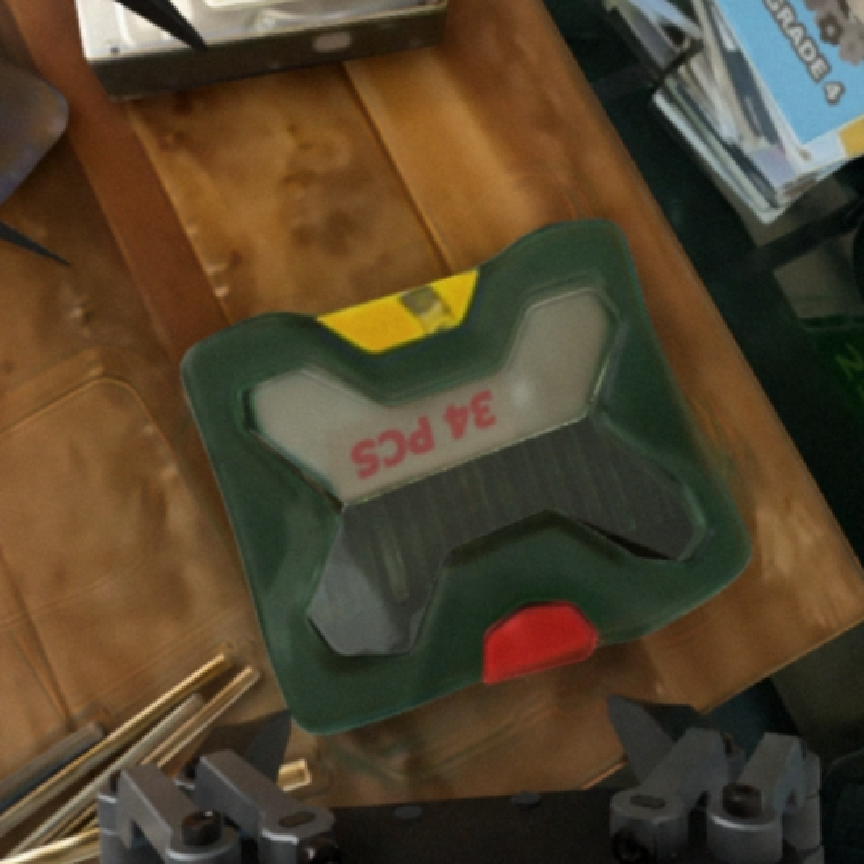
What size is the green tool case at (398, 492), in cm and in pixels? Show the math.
Actual size ≈ 16.7 cm
Edges: (237, 543), (686, 404)
Size in the image = √((686 - 237)² + (543 - 404)²) = 470 px
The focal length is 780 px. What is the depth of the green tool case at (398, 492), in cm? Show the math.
Distance from the camera = focal length · actual size / size in the image = 780 · 16.7 / 470 = 27.7 cm
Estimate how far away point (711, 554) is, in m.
0.276
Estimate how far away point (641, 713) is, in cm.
18.6
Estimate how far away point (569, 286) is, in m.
0.295
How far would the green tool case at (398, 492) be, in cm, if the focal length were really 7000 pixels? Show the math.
Distance from the camera = focal length · actual size / size in the image = 7000 · 16.7 / 470 = 248.7 cm
